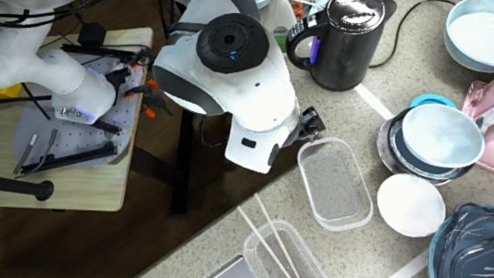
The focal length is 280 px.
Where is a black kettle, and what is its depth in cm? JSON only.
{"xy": [344, 59], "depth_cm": 63.5}
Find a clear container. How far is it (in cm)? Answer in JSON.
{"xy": [340, 211], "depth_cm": 65.4}
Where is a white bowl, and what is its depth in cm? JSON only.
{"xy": [421, 203], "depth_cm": 61.2}
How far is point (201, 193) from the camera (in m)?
1.603
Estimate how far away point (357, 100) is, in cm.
75.2
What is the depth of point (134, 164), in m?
1.031
